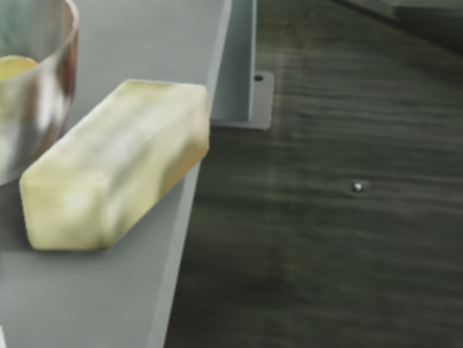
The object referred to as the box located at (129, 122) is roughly 4.5 in long.
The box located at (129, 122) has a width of 2.2 in.
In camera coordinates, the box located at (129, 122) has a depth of 14.6 in.
